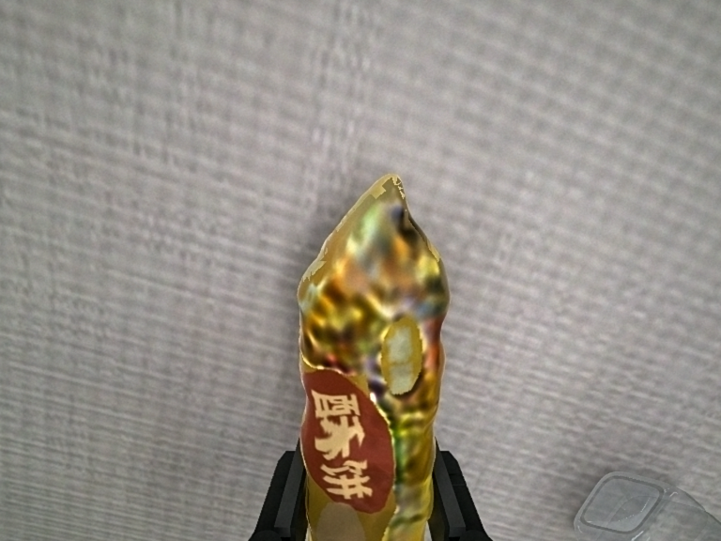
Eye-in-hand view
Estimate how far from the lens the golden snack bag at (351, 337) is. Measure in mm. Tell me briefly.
79 millimetres from the camera.
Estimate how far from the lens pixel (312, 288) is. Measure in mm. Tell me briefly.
79 millimetres from the camera.
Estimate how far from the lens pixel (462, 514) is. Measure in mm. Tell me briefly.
94 millimetres from the camera.
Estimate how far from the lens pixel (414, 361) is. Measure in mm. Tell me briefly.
81 millimetres from the camera.
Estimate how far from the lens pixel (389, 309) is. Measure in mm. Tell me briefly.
77 millimetres from the camera.
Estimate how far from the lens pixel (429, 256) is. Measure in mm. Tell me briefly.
77 millimetres from the camera.
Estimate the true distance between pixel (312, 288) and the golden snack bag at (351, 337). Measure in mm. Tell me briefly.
~18 millimetres
